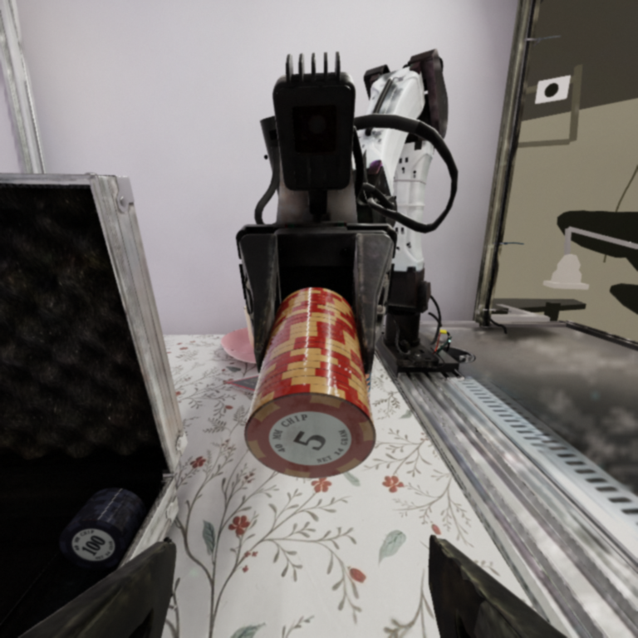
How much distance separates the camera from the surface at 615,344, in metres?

I'd estimate 0.62 metres.

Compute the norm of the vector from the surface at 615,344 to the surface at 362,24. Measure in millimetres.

I'd say 854 millimetres.

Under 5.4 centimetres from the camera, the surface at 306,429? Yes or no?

No.

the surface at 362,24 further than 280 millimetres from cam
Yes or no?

Yes.

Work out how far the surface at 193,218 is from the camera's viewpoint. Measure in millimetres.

It's roughly 711 millimetres from the lens.

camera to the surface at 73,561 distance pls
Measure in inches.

It's roughly 7 inches from the lens.

